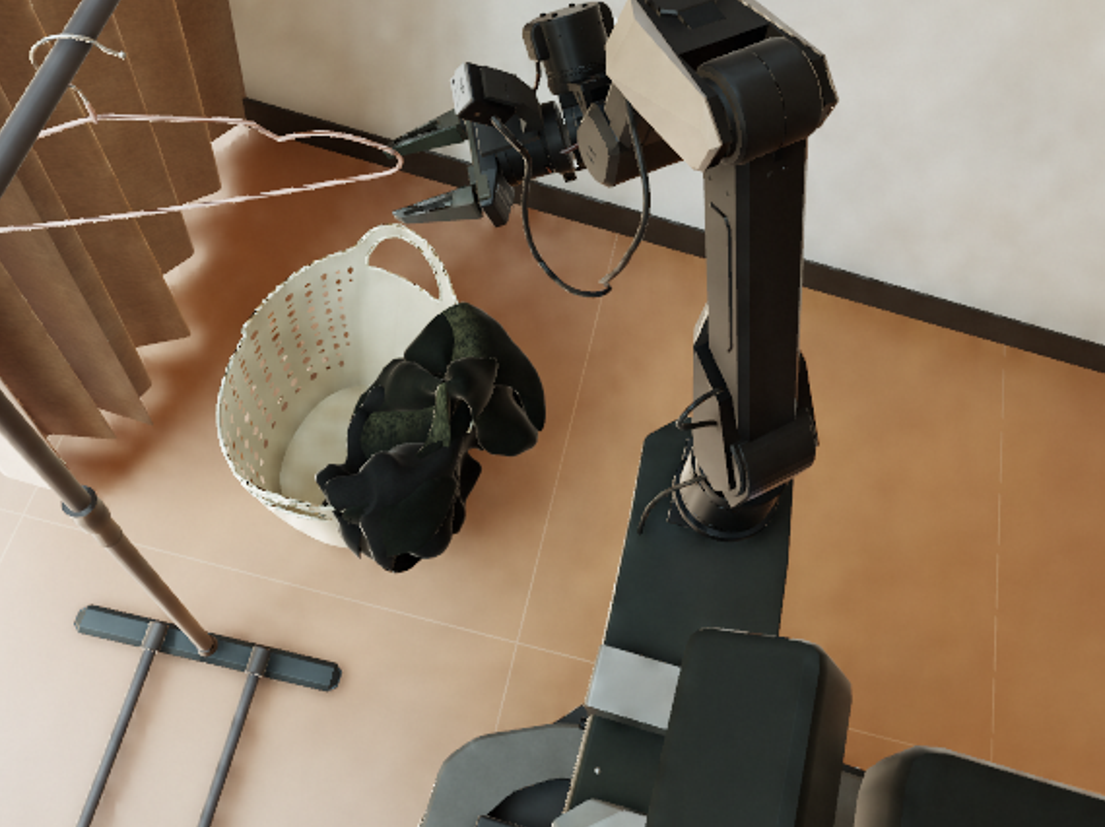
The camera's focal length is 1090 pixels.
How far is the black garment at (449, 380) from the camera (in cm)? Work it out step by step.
Real size ≈ 23.5 cm
Edges: (373, 384), (539, 377)
Apparent size = √((539 - 373)² + (384 - 377)²) = 166 px
Depth = focal length × real size / apparent size = 1090 × 23.5 / 166 = 154.3 cm
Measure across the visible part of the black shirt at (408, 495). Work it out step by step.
Real size ≈ 19.4 cm
Edges: (347, 456), (459, 528)
Apparent size = √((459 - 347)² + (528 - 456)²) = 133 px
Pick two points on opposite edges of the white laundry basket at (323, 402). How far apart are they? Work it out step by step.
Real size ≈ 43.0 cm
Edges: (263, 504), (391, 223)
Apparent size = √((391 - 263)² + (504 - 223)²) = 309 px
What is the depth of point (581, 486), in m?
1.790
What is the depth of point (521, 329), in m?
1.905
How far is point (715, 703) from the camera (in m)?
0.347
